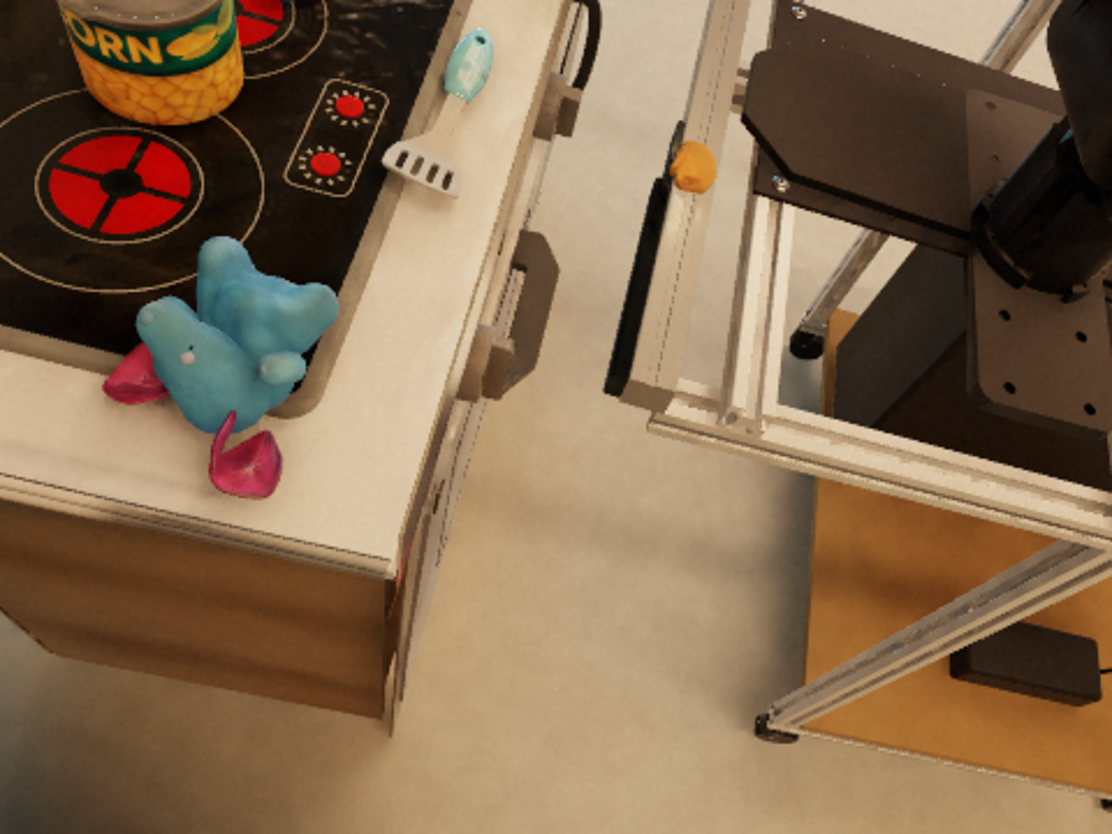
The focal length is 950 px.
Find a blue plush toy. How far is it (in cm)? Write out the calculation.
Position in the image: (205, 378)
Edges: (136, 319), (289, 396)
Span in the image = √((289 − 136)² + (396 − 319)²) = 171 px
Real span ≈ 6.0 cm
Distance from the camera = focal length × real span ÷ span in the image = 950 × 6.0 ÷ 171 = 33.3 cm
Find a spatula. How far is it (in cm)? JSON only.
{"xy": [466, 84], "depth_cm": 46.5}
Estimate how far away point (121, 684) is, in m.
0.785
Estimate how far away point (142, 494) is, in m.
0.344
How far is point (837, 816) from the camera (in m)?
0.889
